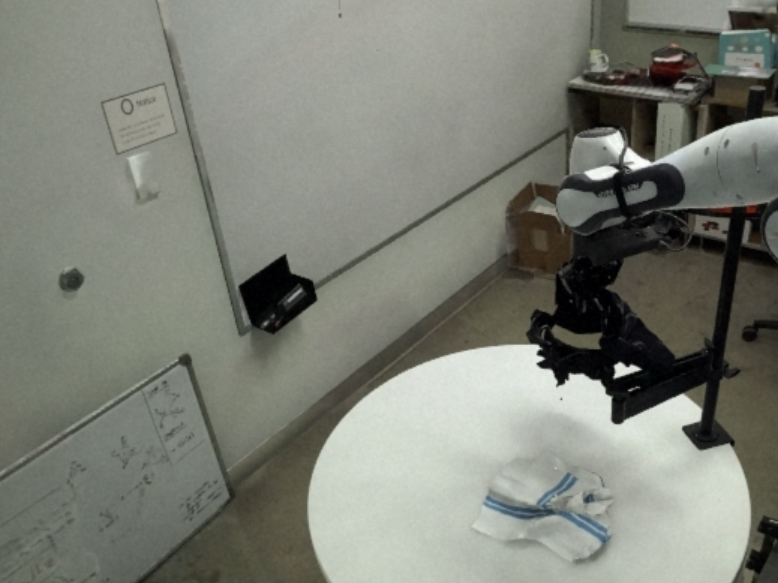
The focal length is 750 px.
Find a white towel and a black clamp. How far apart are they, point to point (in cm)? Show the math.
White towel: pixel (573, 510), depth ≈ 140.2 cm
Black clamp: pixel (696, 375), depth ≈ 151.0 cm
Offset in the image plane ≈ 35.3 cm
Depth offset = 151.0 - 140.2 = 10.8 cm
Distance = √(offset in the image plane² + depth offset²) = √(35.3² + 10.8²) = 36.9 cm
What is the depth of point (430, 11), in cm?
274.0
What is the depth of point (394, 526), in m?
1.47
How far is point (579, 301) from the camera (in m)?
1.41
